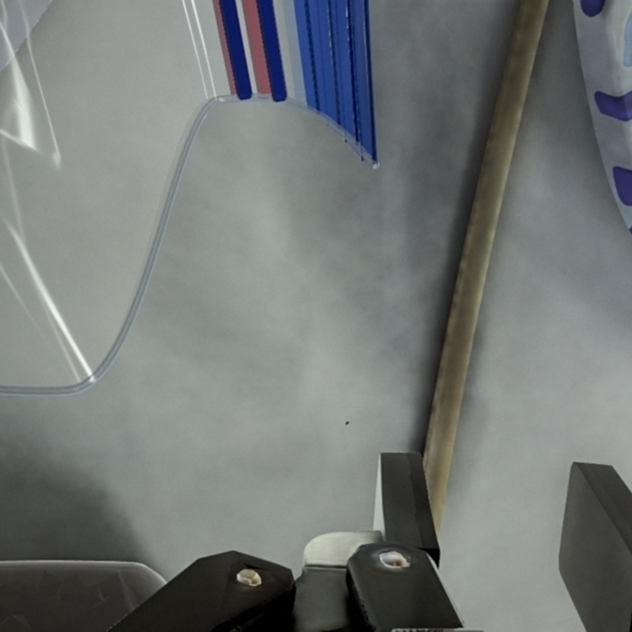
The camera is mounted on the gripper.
[request] Ignoring left-right and up-down, how far ahead of the fingers along the approach axis is the wooden chopstick, in inches? Digits only.
[reply] 0.3
[request] Ignoring left-right and up-down, how far ahead of the fingers along the approach axis is pixel (564, 479), in inches? Digits only.
[reply] 1.2
[request] Ignoring left-right and up-down, how far ahead of the fingers along the approach axis is pixel (333, 243), in inches? Digits only.
[reply] 0.8
[request] Shift needed to aim at the wooden chopstick, excluding any forward motion, in inches?
[reply] right 0.2, then up 3.0
[request] how much sideways and how much vertical for the gripper to target pixel (333, 243)
In inches, please.
[reply] left 1.1, then up 1.8
[request] Should the end effector go left or right so it's aligned with pixel (564, 479)?
[reply] right
